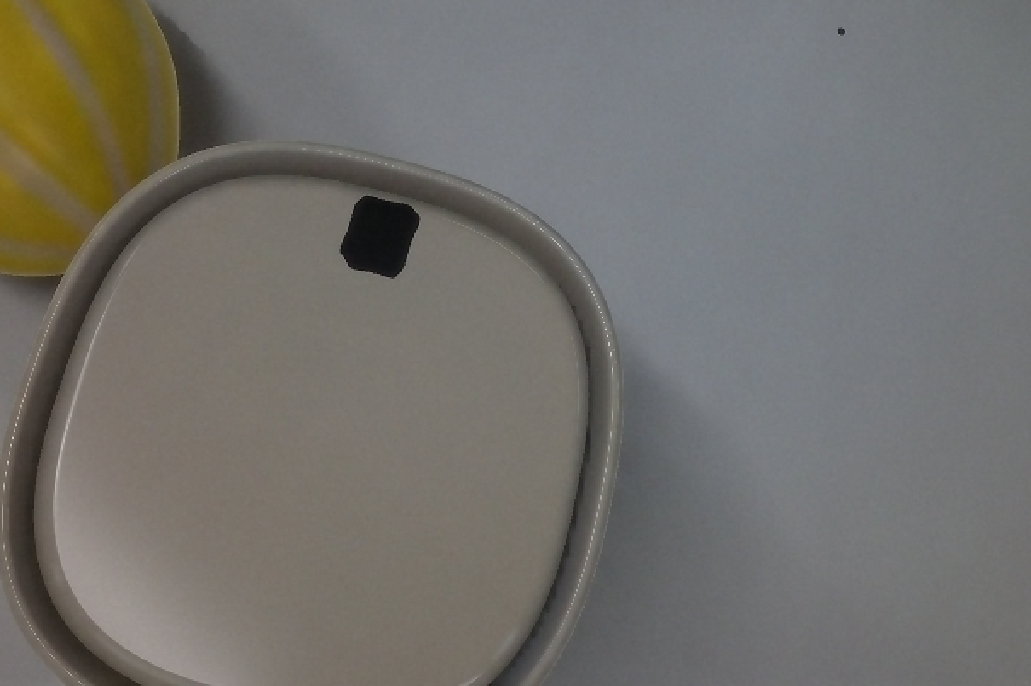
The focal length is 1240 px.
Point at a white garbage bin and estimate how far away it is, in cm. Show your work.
Position in the image: (208, 370)
Endpoints: (10, 412), (623, 412)
Size in pixels = 623 - 10 = 613 px
Real size: about 13.2 cm
Depth = focal length * real size / size in pixels = 1240 * 13.2 / 613 = 26.7 cm
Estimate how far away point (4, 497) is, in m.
0.255
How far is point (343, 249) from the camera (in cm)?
27.9
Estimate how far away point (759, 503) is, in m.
0.419
